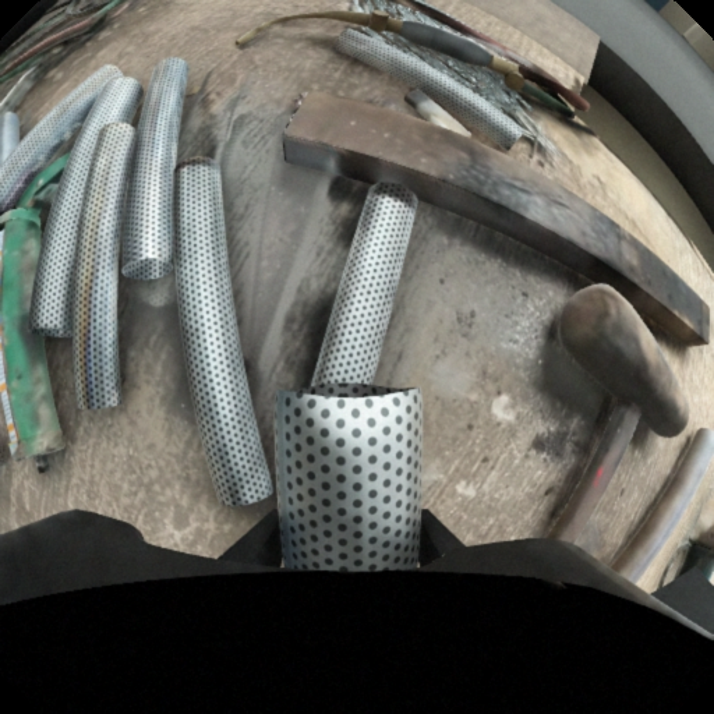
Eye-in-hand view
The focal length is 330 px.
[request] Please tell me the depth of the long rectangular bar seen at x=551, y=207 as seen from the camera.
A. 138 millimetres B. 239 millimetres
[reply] B. 239 millimetres
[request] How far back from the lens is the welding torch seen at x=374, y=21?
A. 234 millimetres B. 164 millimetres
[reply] A. 234 millimetres
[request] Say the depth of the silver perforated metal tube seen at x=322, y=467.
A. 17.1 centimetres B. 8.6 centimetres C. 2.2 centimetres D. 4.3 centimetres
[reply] B. 8.6 centimetres
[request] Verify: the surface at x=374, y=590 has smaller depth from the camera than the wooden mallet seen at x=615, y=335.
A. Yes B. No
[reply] A. Yes
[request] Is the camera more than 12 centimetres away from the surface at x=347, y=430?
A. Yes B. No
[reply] B. No
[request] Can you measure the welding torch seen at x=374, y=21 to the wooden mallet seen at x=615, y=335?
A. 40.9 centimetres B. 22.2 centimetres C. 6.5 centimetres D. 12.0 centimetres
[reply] A. 40.9 centimetres
